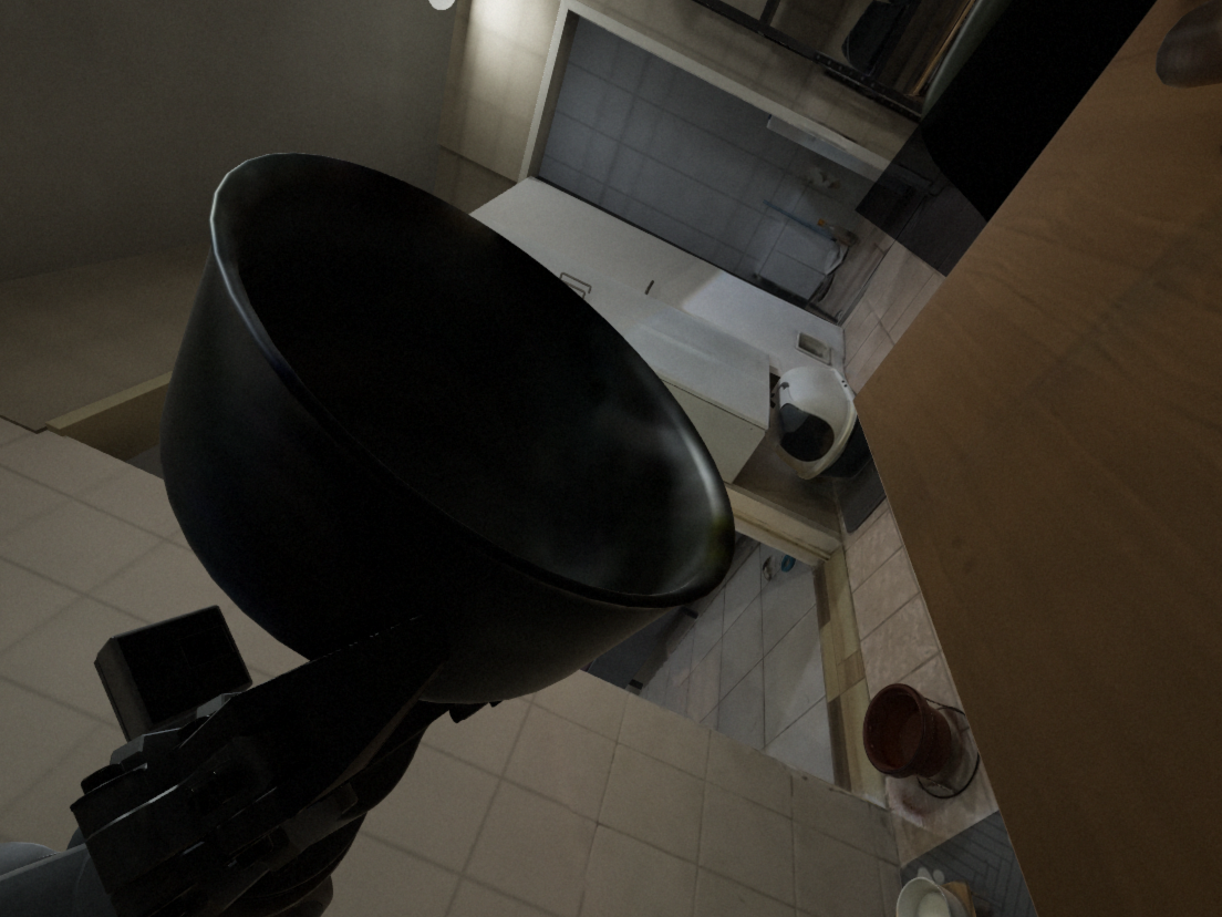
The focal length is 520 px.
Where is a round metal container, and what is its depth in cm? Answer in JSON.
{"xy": [498, 435], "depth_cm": 18.4}
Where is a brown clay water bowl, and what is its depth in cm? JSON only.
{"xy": [899, 713], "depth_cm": 118.5}
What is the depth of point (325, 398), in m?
0.145
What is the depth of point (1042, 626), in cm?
22.4
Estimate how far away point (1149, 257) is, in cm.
25.7
